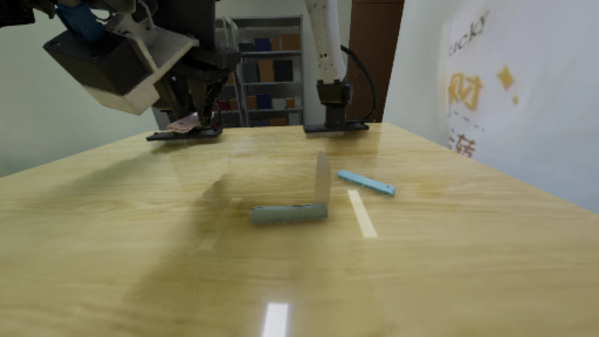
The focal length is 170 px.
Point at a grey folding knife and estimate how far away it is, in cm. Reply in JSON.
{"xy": [317, 213], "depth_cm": 20.1}
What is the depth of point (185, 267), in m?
0.158
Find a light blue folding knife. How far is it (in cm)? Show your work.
Pixel: (371, 185)
Opposite edges: (337, 173), (394, 192)
Span in pixels = √((394 - 337)² + (192 - 173)²) = 60 px
Actual span ≈ 8.8 cm
Depth = focal length × actual span / span in pixels = 170 × 8.8 / 60 = 24.9 cm
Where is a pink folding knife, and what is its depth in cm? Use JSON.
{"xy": [184, 128], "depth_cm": 21.1}
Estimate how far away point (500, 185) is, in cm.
26.0
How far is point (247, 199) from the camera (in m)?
0.250
